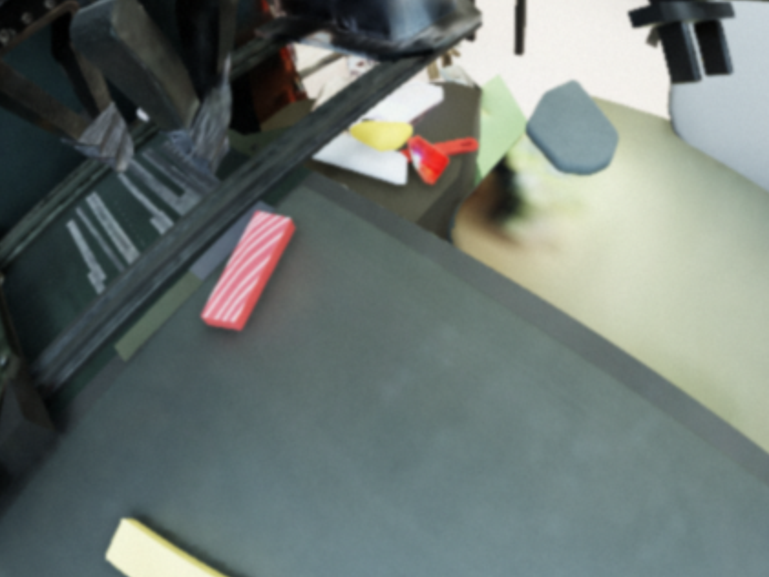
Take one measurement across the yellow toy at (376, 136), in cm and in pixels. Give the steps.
Real size ≈ 8.8 cm
Edges: (352, 136), (410, 136)
Size in the image = 410 - 352 = 58 px
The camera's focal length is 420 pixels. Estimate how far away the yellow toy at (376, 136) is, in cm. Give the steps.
Distance from the camera = focal length × real size / size in the image = 420 × 8.8 / 58 = 63.7 cm
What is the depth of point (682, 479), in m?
0.129
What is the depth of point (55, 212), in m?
0.337
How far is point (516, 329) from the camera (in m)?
0.195
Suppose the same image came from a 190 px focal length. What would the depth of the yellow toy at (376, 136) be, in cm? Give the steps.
Distance from the camera = focal length × real size / size in the image = 190 × 8.8 / 58 = 28.8 cm
